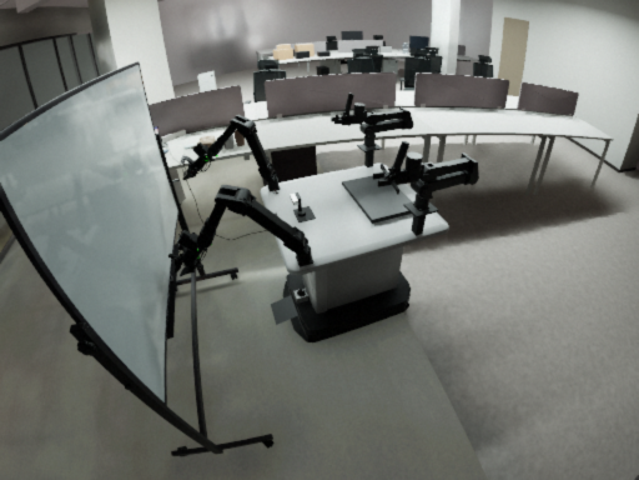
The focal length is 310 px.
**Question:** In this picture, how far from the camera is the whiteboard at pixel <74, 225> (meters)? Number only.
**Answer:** 0.58

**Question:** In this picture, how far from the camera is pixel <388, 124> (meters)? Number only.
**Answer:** 1.68

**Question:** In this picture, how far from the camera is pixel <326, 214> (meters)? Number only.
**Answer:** 1.49

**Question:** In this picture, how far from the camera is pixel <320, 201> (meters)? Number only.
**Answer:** 1.57

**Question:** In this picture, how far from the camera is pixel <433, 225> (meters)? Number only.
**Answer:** 1.39

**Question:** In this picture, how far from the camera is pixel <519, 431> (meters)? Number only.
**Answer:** 1.20

